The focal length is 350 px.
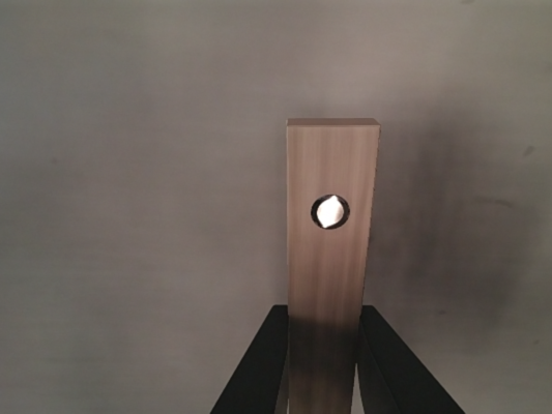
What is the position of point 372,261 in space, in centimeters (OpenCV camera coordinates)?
(3.4, 1.9, 12.2)

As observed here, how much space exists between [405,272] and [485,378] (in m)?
0.067

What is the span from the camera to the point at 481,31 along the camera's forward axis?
0.092m

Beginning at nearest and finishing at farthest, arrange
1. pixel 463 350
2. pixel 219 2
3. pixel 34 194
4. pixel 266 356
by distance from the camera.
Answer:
1. pixel 266 356
2. pixel 219 2
3. pixel 34 194
4. pixel 463 350

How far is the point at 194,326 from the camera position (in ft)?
0.445

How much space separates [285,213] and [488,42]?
0.075 m

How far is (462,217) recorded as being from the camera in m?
0.114

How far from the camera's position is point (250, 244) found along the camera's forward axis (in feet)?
0.395

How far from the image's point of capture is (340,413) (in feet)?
0.322

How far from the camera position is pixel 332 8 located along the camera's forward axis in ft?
0.298

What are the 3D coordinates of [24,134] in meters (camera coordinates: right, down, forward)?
(-0.073, -0.021, 0.107)

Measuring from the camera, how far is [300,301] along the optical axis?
0.268ft

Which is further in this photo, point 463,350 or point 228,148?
point 463,350

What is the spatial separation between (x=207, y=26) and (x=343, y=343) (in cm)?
8.8

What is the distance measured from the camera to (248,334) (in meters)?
0.137

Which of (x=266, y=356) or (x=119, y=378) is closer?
(x=266, y=356)

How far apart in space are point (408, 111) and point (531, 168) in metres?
0.045
